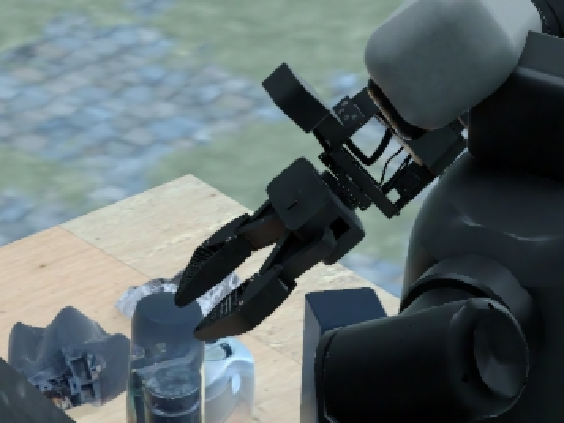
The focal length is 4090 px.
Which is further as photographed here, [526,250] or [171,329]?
[171,329]

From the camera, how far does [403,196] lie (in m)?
3.520

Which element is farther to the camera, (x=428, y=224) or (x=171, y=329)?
(x=171, y=329)

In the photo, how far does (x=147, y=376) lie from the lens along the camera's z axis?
3.851m

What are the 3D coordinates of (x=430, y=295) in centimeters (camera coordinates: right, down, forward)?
(10.7, 6.1, 296.4)

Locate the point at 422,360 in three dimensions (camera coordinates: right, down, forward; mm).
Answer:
(100, 106, 2901)

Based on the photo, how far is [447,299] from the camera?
2.953 meters

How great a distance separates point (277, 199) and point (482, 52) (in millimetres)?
518

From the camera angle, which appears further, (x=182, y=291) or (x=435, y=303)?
(x=182, y=291)

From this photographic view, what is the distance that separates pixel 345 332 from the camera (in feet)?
9.741

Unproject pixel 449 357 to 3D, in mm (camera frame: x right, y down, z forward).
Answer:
(118, 103, 2889)

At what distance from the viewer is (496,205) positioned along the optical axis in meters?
3.026

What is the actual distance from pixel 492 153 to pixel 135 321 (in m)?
0.832

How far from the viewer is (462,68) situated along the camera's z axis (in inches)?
119.42

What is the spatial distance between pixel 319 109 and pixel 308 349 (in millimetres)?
546

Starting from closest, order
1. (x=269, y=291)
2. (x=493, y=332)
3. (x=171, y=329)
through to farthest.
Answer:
(x=493, y=332) → (x=269, y=291) → (x=171, y=329)

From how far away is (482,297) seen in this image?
9.707 ft

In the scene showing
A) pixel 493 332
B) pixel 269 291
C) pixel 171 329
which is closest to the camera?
pixel 493 332

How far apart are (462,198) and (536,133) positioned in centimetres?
7.5

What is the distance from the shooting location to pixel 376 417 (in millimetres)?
2939

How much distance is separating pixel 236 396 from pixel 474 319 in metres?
1.135

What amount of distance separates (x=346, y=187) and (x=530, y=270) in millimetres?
523

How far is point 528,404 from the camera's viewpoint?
9.919 feet
